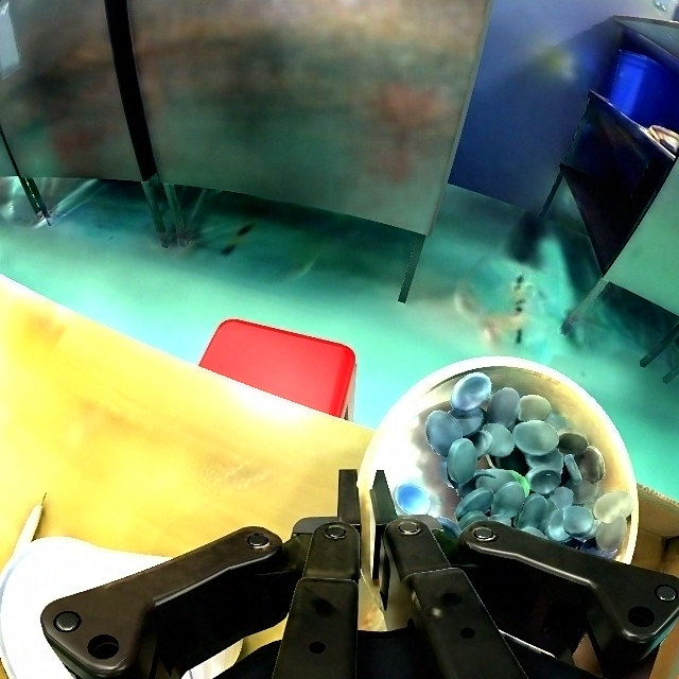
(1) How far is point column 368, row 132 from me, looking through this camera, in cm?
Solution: 83.5 centimeters
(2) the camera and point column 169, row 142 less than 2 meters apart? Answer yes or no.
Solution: yes
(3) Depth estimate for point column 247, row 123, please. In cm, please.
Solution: 90.1 centimeters
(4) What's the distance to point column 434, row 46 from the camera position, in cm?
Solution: 59.5 centimeters
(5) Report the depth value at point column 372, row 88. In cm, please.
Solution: 73.0 centimeters
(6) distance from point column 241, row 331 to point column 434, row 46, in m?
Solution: 0.789 meters
